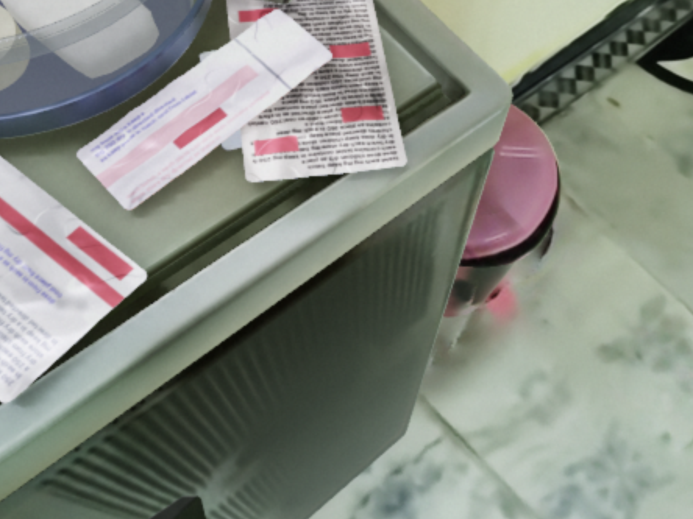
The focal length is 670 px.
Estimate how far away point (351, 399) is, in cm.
58.8
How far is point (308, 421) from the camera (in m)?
0.533
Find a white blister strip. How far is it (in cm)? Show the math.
Location: (256, 63)
Edges: (101, 183), (305, 30)
Span in the image = √((305 - 101)² + (183 - 30)²) = 255 px
Real span ≈ 11.6 cm
Distance from the camera = focal length · real span / span in the image = 670 · 11.6 / 255 = 30.5 cm
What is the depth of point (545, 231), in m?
0.899
